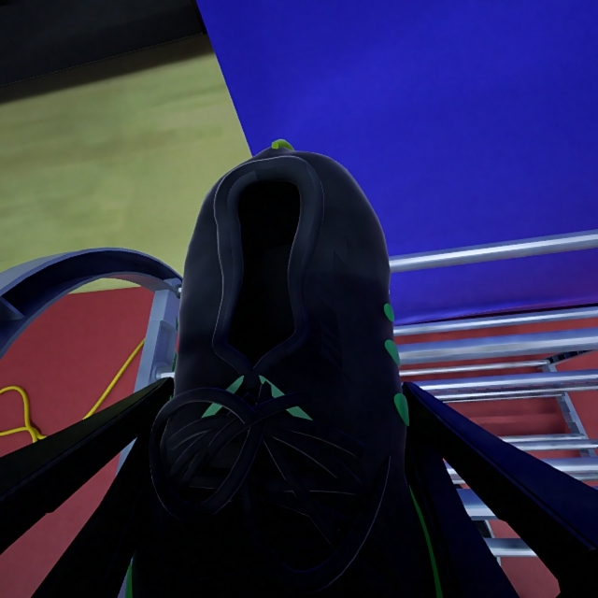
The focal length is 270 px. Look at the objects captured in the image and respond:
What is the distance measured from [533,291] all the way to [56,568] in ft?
2.096

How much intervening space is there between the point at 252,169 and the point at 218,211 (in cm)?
1.8

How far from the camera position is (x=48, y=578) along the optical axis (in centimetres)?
6.3

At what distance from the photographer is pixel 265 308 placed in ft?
0.399

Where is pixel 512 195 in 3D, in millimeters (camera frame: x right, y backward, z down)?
(216, -274, -105)

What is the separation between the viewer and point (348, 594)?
5.8cm

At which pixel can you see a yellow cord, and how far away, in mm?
(35, 434), 727 mm

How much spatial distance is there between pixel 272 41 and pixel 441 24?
0.323ft

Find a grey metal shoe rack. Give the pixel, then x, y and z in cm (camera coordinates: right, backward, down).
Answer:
(502,345), at (11.6, -15.4, 2.6)

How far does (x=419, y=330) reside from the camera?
1.065 ft

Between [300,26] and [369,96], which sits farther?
[369,96]

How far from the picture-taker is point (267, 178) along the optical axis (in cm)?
9.2

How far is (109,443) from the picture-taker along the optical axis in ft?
0.206

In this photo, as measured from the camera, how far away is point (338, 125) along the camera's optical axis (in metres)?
0.205

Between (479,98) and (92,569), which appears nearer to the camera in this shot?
(92,569)

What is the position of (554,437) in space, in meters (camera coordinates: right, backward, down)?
(0.486, -0.514, 0.264)

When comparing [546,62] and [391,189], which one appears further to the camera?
[391,189]

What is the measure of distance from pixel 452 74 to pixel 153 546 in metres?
0.277

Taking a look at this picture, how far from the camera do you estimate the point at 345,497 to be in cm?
6.5
